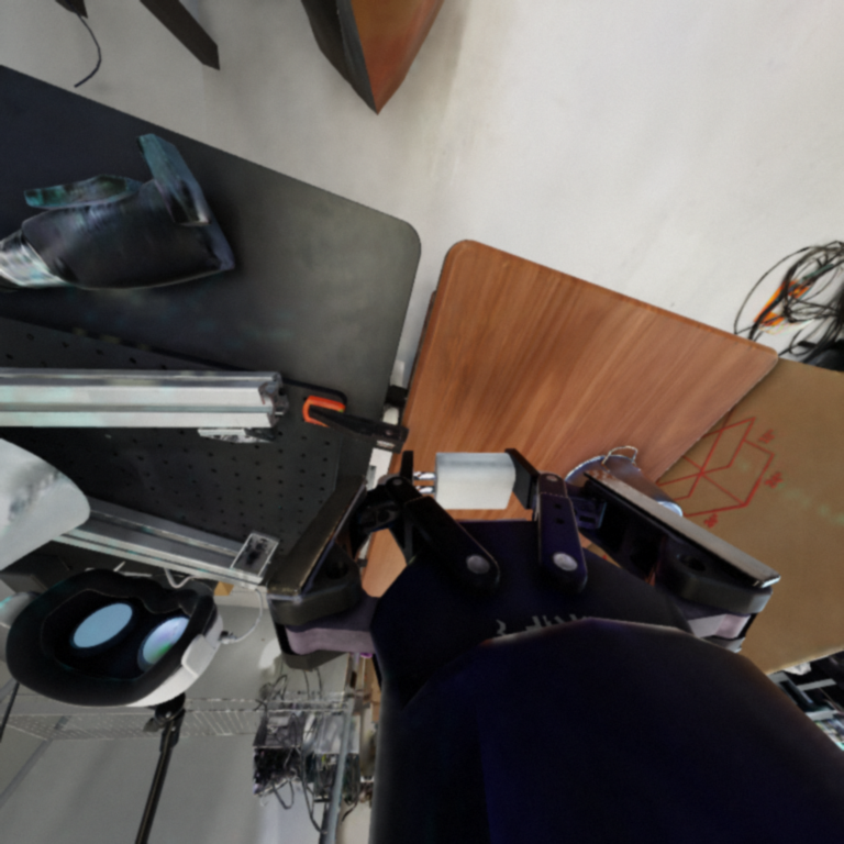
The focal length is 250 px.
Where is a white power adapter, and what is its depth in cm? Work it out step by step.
Pixel: (474, 473)
Opposite edges: (434, 480), (515, 480)
Size in the image = 515 - 434 = 81 px
Actual size ≈ 4.9 cm
Distance = focal length * actual size / size in the image = 250 * 4.9 / 81 = 15.1 cm
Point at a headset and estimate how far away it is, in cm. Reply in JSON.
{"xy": [114, 621], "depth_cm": 31.2}
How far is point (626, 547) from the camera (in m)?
0.100
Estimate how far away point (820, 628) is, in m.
0.197
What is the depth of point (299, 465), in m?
0.297
